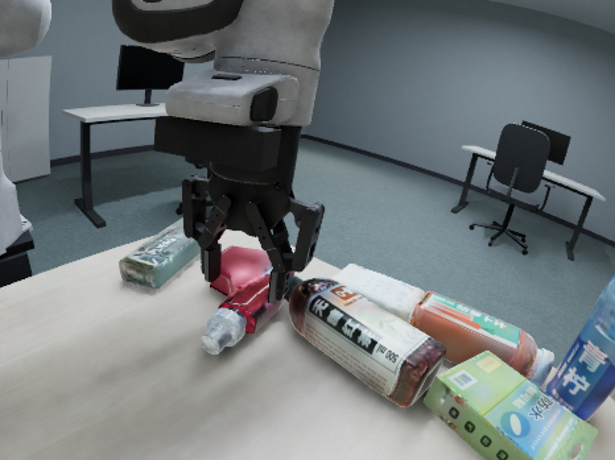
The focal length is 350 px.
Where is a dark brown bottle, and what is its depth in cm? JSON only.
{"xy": [384, 343], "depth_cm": 29.3}
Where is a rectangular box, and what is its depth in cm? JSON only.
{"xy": [165, 253], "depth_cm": 39.4}
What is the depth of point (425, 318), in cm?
36.3
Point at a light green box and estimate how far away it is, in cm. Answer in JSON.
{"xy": [510, 440], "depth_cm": 22.9}
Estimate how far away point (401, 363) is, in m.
0.279
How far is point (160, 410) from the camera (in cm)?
23.4
